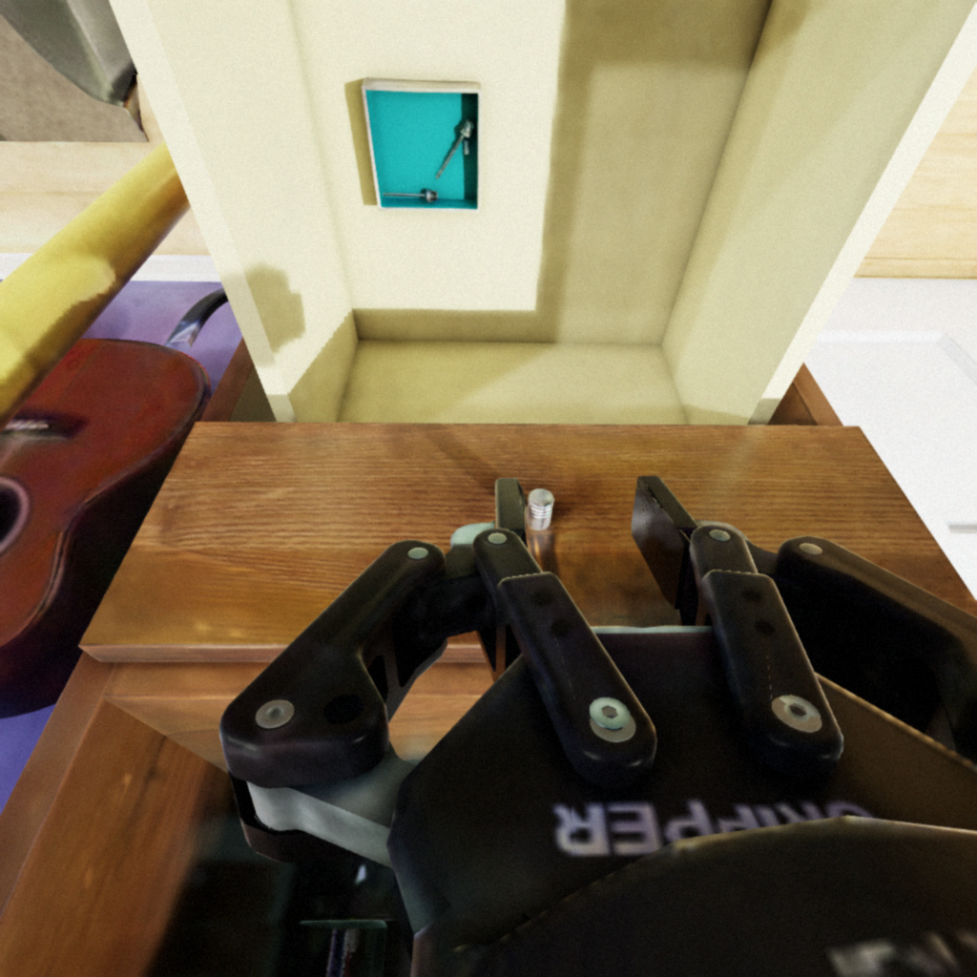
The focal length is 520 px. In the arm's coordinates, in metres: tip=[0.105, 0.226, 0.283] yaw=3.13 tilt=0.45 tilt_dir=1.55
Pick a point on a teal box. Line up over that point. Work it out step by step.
Teal box: pixel (430, 110)
Spot straight below the gripper: (525, 164)
Offset right in the picture ≈ -0.062 m
Offset up in the picture ≈ 0.031 m
Picture right, in the arm's axes = (cos(yaw), sin(yaw)) = (cos(3.13), sin(3.13)) = (-1.000, 0.012)
Picture up, in the arm's axes = (-sin(yaw), cos(yaw)) = (-0.012, -1.000)
Move = offset right · picture right + offset up · picture up = -0.062 · (-1.000, 0.012) + 0.031 · (-0.012, -1.000) = (0.062, -0.032) m
New position = tip + move = (0.105, 0.226) + (0.062, -0.032) = (0.167, 0.194) m
Length of the move = √(0.062² + (-0.032)²) = 0.070 m
Lined up already (within 0.02 m)? 0.070 ≥ 0.02, so no
